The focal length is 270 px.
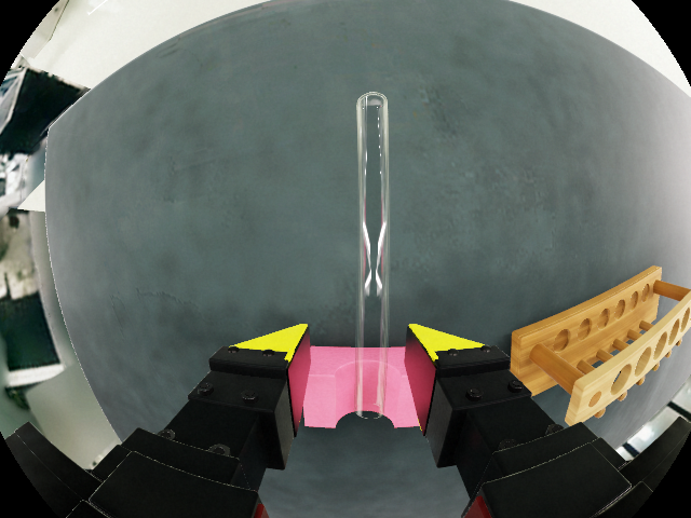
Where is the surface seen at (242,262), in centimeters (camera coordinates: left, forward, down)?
(7.0, 17.2, 0.3)

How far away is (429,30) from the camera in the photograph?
0.143 m

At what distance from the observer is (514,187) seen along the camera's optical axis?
15.9 cm

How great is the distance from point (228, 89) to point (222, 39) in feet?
0.181

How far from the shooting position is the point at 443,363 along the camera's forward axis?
0.209 feet

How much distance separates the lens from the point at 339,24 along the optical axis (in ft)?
0.475

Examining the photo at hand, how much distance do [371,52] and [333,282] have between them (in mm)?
165

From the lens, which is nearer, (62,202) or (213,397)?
(213,397)

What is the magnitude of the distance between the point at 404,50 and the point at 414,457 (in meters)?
0.338

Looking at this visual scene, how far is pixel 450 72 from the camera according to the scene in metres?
0.149

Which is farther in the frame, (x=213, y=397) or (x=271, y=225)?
(x=271, y=225)

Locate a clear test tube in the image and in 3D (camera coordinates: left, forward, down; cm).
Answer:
(376, 242), at (-1.6, 13.7, -0.9)

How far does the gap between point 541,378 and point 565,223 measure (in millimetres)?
129

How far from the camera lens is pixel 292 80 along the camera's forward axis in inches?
6.03

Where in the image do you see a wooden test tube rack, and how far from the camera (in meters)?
(571, 338), 0.159 meters

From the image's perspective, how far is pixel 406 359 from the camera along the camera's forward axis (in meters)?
0.102

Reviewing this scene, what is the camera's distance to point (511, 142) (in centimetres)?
15.4

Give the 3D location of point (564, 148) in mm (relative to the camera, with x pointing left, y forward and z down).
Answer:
(-178, 152, -90)

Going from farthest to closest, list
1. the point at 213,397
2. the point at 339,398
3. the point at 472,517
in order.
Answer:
the point at 339,398
the point at 213,397
the point at 472,517
